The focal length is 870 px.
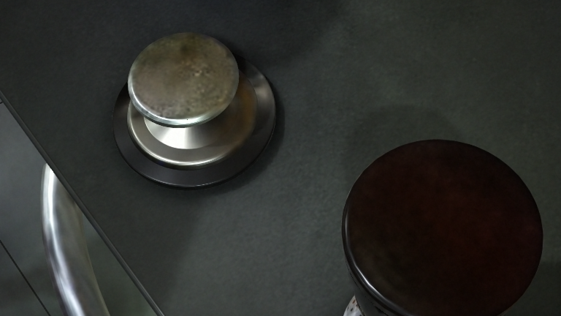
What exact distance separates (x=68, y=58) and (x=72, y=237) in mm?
109

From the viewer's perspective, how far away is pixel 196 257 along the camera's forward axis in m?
0.412

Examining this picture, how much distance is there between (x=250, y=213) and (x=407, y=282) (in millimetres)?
179

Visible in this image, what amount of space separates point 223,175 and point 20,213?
1.029 m

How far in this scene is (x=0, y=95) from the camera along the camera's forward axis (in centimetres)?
45.8

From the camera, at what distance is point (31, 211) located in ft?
4.486

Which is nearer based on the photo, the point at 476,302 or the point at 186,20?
the point at 476,302

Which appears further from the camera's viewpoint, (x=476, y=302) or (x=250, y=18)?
(x=250, y=18)

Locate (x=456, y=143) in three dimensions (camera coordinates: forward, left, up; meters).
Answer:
(0.266, -0.054, 0.005)

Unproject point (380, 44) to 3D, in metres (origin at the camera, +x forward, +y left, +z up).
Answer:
(0.455, -0.052, 0.060)

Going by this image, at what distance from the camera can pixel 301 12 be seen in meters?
0.467

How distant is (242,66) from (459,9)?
120 millimetres

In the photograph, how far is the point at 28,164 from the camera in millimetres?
1402

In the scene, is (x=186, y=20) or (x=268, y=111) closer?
(x=268, y=111)

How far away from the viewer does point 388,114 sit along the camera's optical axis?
1.435 feet

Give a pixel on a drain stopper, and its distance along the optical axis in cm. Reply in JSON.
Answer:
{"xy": [206, 142], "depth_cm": 41.7}

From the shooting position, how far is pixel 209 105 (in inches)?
15.53

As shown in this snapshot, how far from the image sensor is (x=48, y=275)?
4.331 feet
